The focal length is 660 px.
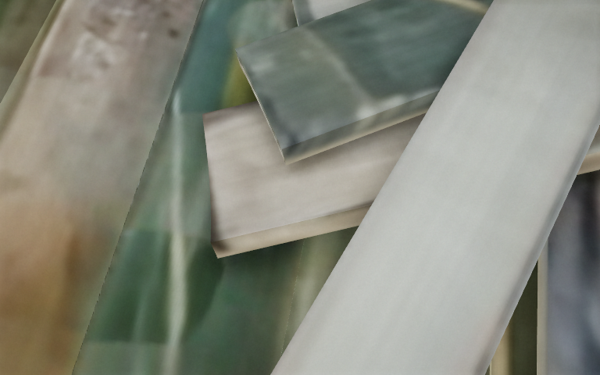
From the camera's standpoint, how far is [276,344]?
179mm

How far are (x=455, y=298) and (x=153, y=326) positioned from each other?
8.1 centimetres

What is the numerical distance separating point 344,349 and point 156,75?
12.3 cm

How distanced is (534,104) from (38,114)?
149 millimetres

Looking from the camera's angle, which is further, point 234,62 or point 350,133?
point 234,62

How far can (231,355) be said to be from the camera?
0.575ft

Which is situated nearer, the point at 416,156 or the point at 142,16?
the point at 416,156

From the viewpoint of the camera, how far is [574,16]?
0.183 metres

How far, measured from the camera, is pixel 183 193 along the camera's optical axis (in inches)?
7.89

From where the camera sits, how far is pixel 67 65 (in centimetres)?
22.2

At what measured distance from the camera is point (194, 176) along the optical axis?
0.203 metres

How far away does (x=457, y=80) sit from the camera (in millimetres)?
176

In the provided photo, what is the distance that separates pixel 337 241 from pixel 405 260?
0.145 feet

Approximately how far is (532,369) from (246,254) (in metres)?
0.085

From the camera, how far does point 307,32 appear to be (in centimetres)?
20.5

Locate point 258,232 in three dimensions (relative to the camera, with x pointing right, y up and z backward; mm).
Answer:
(-11, -12, -171)

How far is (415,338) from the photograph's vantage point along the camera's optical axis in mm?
144

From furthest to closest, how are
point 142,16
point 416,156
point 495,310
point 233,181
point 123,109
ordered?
point 142,16 > point 123,109 > point 233,181 > point 416,156 > point 495,310

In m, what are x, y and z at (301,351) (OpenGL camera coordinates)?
(0.000, -0.036, -0.145)

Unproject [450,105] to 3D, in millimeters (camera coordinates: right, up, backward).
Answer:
(39, 21, -172)

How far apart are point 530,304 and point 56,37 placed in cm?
17.7

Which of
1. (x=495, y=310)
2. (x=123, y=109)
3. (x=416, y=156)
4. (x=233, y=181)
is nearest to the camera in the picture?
(x=495, y=310)
